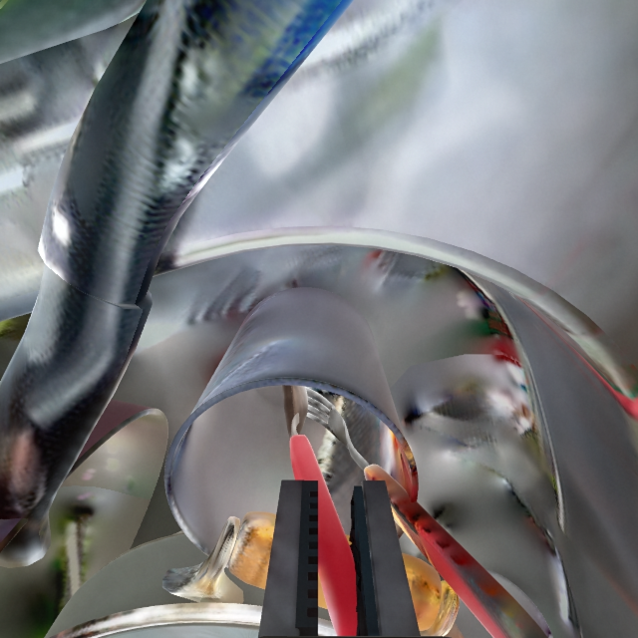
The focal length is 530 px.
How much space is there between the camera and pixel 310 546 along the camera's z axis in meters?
0.11

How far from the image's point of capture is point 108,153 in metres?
0.10

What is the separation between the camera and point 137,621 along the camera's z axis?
191 mm

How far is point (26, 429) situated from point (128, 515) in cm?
22.2

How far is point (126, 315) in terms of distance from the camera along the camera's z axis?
123 millimetres

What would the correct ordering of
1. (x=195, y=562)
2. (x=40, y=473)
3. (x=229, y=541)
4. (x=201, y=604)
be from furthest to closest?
(x=195, y=562) → (x=201, y=604) → (x=229, y=541) → (x=40, y=473)

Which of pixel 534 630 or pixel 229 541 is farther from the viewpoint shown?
pixel 229 541

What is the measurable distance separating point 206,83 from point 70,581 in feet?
1.11

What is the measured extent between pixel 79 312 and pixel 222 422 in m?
0.14

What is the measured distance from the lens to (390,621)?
0.310 feet

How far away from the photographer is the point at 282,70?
0.09 m

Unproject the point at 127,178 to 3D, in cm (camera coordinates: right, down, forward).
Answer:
(-3.7, -2.7, 10.3)

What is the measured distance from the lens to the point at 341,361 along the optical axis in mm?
194

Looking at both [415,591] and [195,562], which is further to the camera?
[195,562]

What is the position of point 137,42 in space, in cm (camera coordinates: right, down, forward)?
(-3.2, -4.9, 9.4)

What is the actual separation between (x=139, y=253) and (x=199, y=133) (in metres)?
0.03

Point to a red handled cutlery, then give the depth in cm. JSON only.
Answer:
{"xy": [439, 547], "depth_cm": 16.5}

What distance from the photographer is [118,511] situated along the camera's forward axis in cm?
32.8
